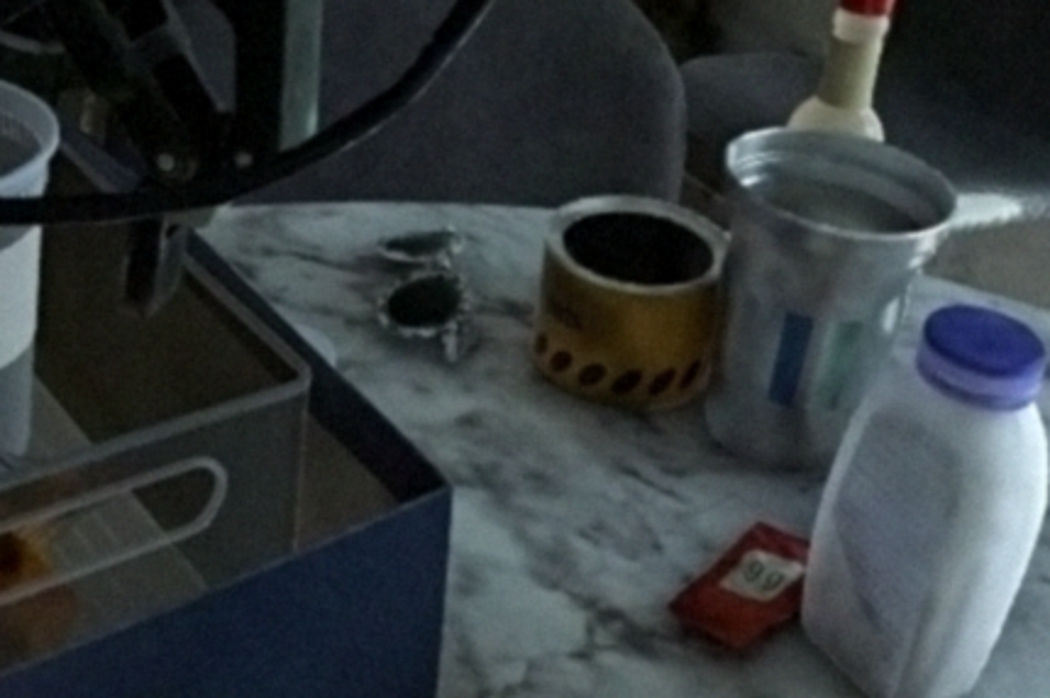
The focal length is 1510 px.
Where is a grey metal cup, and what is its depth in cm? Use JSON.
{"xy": [797, 201], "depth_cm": 65.4}
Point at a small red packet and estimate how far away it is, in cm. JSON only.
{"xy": [736, 601], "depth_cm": 54.2}
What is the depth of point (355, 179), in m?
1.104
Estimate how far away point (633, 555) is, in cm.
57.8
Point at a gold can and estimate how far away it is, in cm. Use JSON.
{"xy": [601, 311], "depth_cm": 64.4}
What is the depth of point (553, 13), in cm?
108.0
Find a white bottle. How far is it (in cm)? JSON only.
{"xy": [926, 521], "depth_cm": 47.9}
